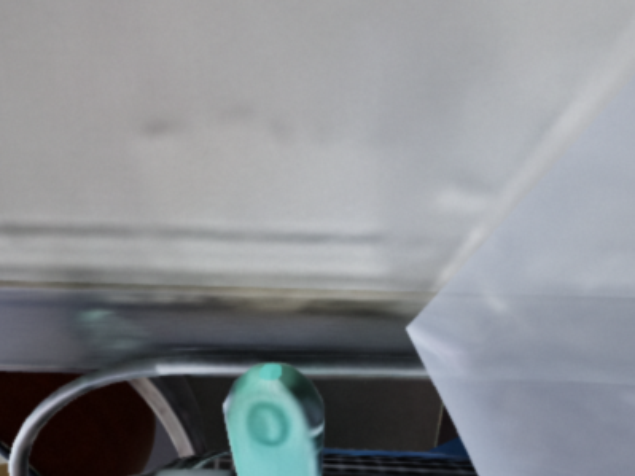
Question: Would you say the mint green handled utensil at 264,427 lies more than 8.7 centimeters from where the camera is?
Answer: no

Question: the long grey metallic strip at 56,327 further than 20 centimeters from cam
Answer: no

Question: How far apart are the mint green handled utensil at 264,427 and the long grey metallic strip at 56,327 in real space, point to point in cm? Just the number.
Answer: 5.1

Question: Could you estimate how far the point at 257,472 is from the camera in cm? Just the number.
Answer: 6.9

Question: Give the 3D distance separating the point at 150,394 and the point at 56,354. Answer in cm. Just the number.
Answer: 16.2

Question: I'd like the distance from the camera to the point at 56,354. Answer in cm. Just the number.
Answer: 7.8

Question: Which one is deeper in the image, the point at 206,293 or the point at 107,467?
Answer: point at 107,467

